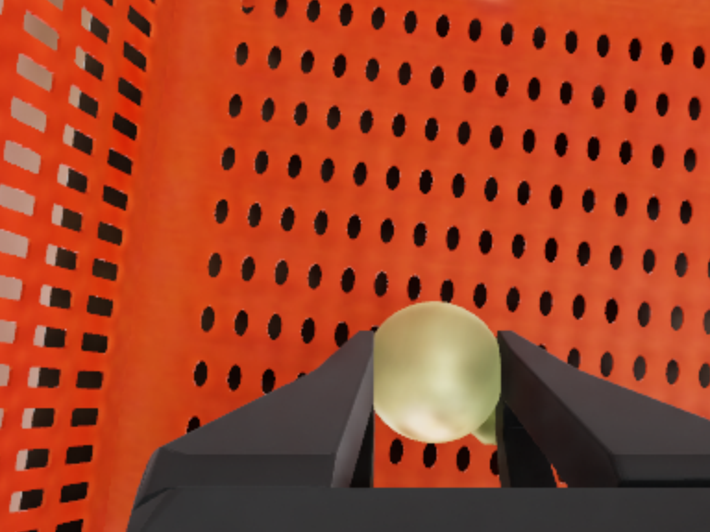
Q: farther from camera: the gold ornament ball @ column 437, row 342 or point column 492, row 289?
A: Point column 492, row 289.
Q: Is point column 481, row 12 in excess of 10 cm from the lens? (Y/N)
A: Y.
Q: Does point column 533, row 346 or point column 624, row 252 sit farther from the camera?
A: Point column 624, row 252.
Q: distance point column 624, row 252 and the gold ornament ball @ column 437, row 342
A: 6.6 cm.
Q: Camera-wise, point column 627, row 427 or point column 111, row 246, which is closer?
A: Point column 627, row 427.
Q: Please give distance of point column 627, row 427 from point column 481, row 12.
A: 12.8 cm.
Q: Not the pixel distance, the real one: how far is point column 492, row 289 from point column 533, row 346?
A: 5.2 cm.
